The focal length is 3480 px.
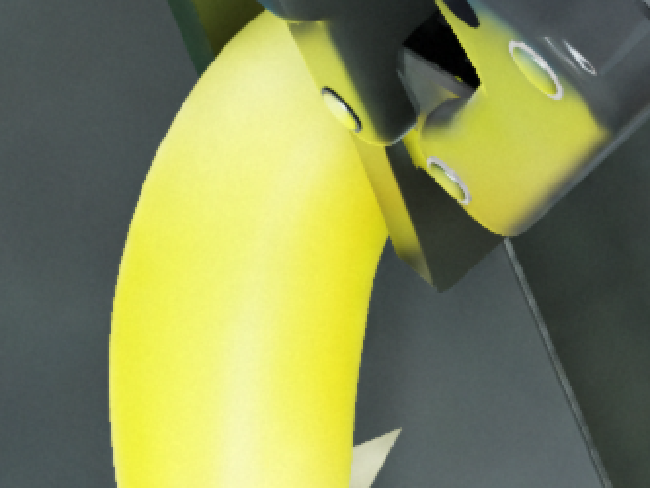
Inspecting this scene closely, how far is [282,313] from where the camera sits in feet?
1.227

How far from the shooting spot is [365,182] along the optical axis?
0.380m

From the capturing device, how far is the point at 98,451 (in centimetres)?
48.2

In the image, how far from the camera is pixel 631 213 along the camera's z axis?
4.045 feet

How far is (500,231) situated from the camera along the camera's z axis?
1.104 ft

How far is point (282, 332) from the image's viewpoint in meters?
0.374

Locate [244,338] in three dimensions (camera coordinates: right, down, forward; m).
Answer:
(-0.009, 0.010, 0.373)

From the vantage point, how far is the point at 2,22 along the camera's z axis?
50.3 centimetres

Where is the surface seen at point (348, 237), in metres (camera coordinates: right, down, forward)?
(0.003, -0.001, 0.380)

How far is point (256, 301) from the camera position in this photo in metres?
0.374

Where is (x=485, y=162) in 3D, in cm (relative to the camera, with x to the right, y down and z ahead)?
(1.5, -0.8, 32.3)

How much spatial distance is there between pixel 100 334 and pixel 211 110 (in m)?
0.110

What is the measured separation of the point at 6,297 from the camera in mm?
491
